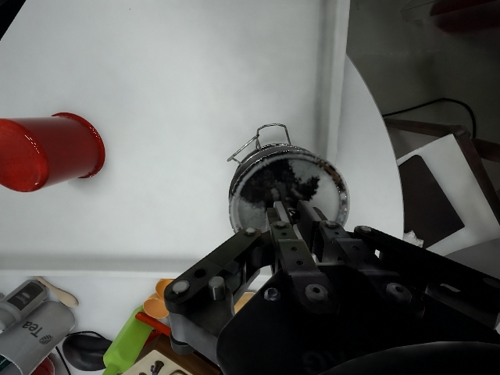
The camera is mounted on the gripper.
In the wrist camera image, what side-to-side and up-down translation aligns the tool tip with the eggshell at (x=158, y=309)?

left 18.6 centimetres, down 24.9 centimetres

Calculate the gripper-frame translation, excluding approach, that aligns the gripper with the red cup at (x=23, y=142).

left 25.9 centimetres, up 4.6 centimetres

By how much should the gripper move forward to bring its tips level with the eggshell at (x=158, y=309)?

14.4 centimetres

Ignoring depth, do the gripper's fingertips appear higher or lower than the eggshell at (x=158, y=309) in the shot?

higher

